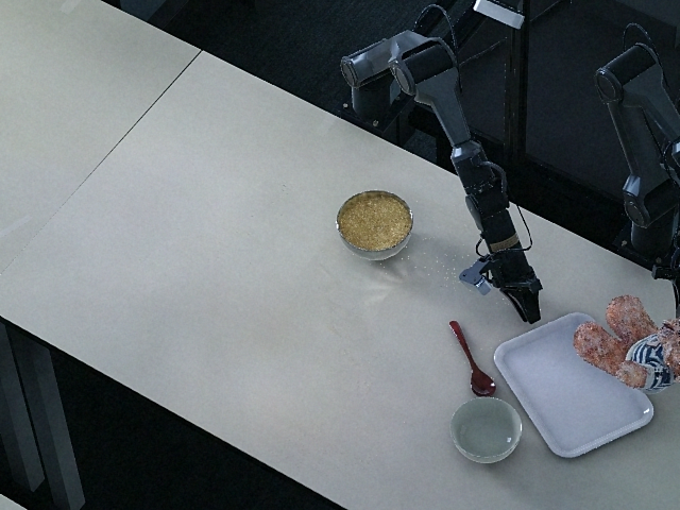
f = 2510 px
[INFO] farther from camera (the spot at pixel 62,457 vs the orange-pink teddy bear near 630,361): the spot at pixel 62,457
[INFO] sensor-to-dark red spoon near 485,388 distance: 4.35 m
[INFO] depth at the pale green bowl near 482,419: 4.30 m
